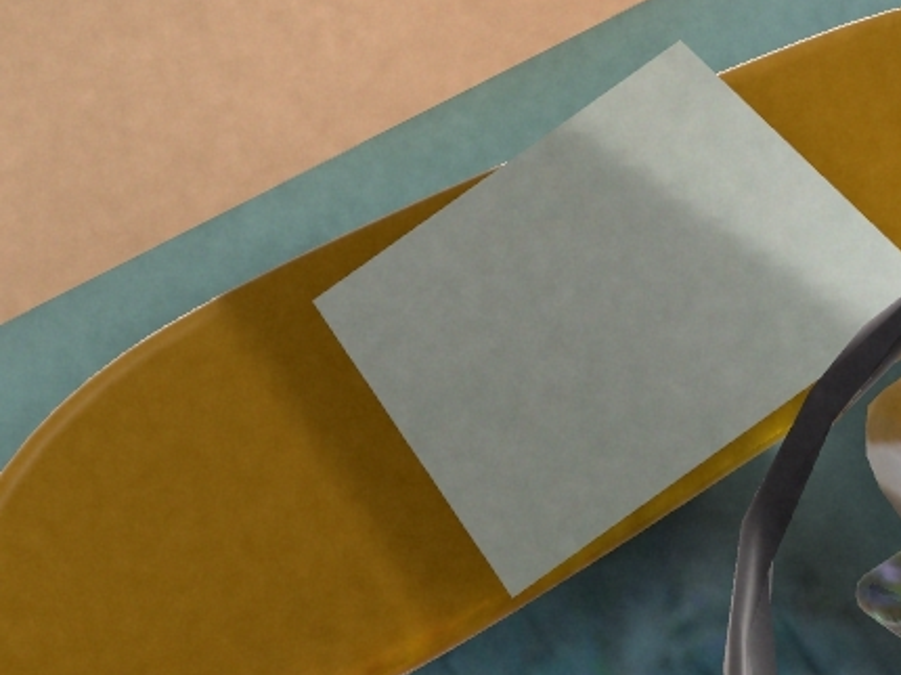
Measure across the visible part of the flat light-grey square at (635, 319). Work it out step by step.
Physical span: about 5.9 cm
Edges: (518, 155), (724, 444)
Span in the image = sqrt((724 - 518)^2 + (444 - 155)^2) = 355 px
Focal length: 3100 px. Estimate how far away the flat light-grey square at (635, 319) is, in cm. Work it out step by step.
Depth = focal length * physical span / span in the image = 3100 * 5.9 / 355 = 51.5 cm
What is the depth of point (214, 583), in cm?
48.3
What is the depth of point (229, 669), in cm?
48.0
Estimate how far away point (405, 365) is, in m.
0.494
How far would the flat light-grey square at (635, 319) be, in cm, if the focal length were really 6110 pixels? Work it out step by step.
Depth = focal length * physical span / span in the image = 6110 * 5.9 / 355 = 101.5 cm
